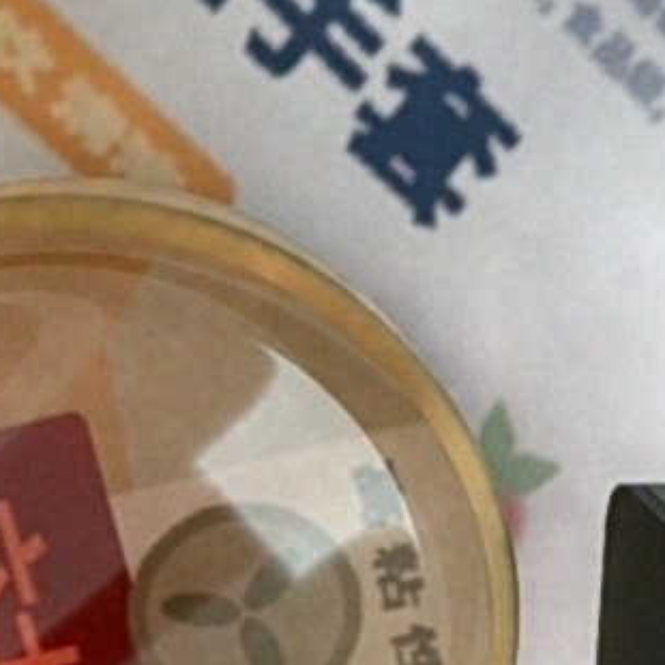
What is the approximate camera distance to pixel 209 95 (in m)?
0.139

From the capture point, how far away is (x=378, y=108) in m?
0.141

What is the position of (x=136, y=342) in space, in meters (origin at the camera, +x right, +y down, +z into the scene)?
(-0.016, 0.001, 0.118)

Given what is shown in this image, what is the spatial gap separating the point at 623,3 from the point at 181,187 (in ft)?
0.147

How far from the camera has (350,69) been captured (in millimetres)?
140

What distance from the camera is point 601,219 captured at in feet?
0.477

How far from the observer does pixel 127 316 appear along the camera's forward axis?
4.64 inches

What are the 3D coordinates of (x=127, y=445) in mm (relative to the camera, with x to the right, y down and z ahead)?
(-17, 9, 120)

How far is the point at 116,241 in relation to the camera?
0.116 metres

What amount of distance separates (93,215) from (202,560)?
0.031 m

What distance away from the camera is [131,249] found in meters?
0.116

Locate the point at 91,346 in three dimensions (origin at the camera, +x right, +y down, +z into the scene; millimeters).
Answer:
(-20, 1, 118)

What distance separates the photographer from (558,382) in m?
0.148

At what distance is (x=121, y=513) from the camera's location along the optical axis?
4.77 inches
